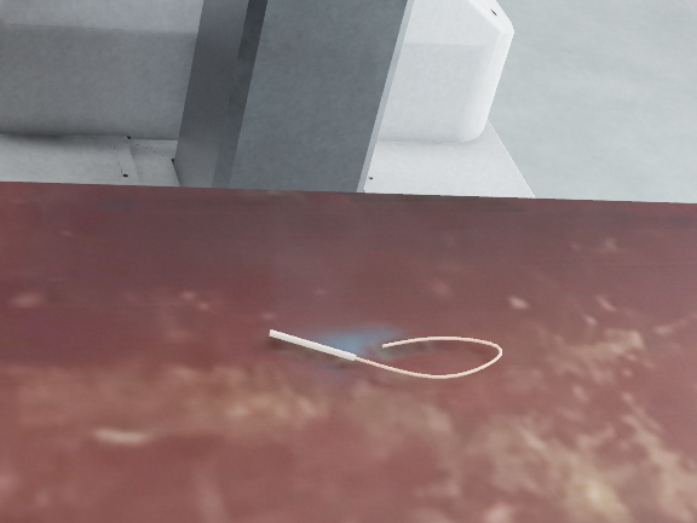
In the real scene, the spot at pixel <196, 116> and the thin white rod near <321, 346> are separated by 0.97 m, point to point.
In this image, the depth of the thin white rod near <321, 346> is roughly 0.31 m.
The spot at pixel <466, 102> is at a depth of 1.43 m.
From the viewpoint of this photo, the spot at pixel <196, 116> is 1.27 m away.
